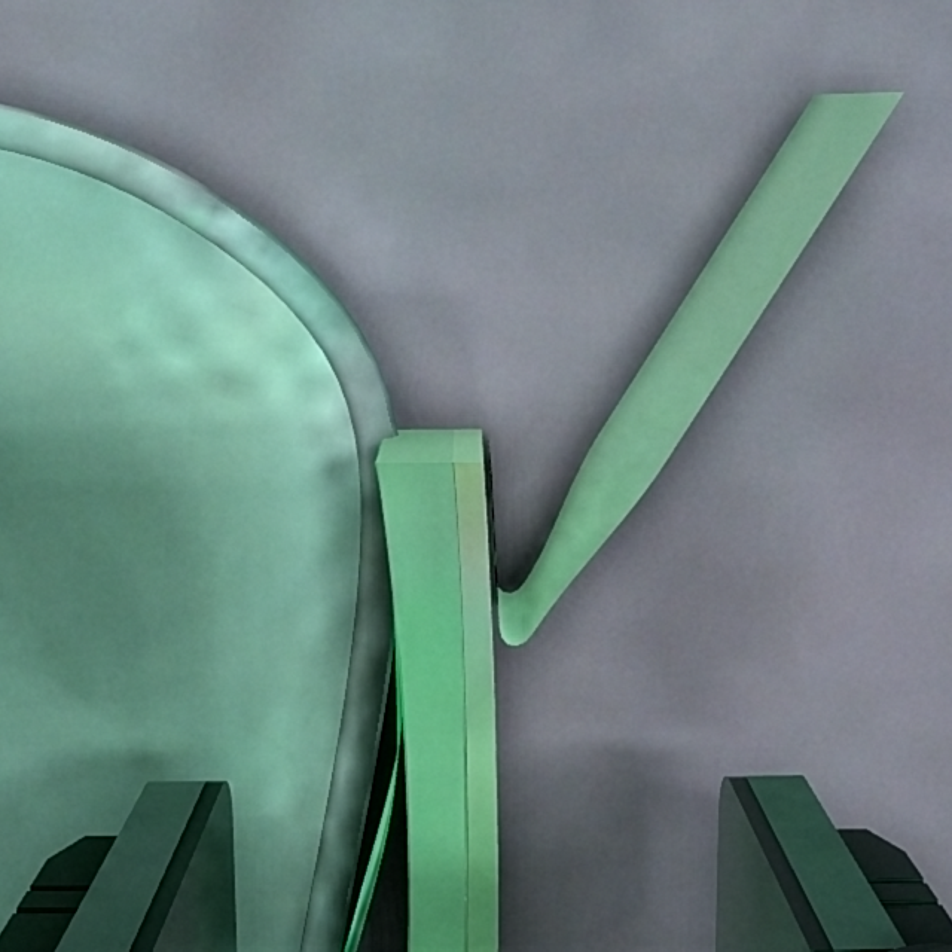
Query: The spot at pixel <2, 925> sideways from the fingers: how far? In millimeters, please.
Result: It comes to 48 millimetres left.
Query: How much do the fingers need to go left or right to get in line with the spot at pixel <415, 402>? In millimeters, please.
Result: It comes to 6 millimetres left.
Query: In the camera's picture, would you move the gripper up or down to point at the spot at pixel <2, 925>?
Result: It's down.
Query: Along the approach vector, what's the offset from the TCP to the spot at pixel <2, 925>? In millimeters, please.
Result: The spot at pixel <2, 925>: 23 millimetres.
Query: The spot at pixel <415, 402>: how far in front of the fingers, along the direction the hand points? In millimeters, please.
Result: About 28 millimetres along the axis.
